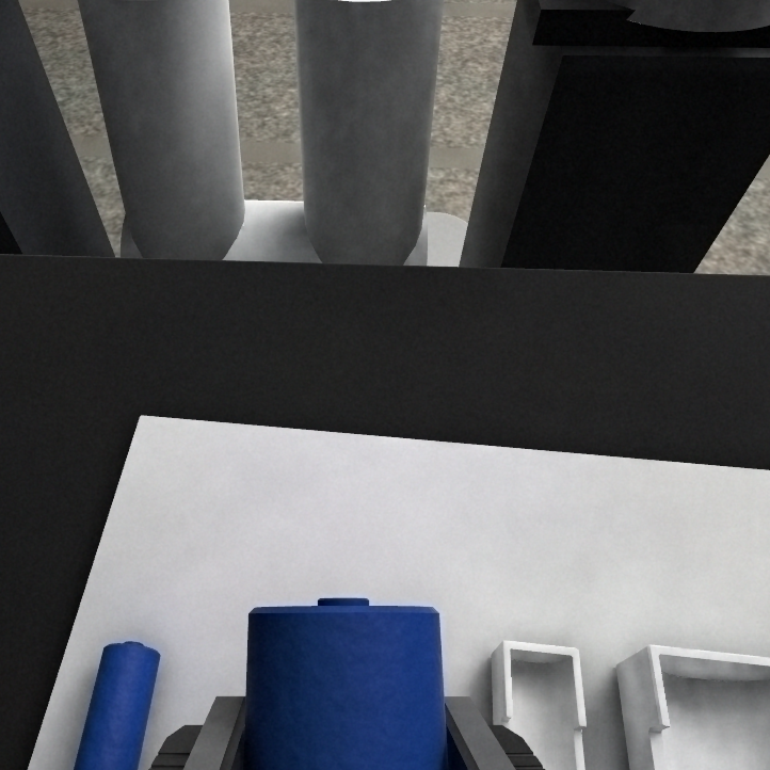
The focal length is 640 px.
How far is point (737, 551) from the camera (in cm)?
18.3
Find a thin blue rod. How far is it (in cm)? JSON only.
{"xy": [119, 734], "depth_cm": 14.8}
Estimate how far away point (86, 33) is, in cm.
44.7
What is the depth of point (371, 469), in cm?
20.0
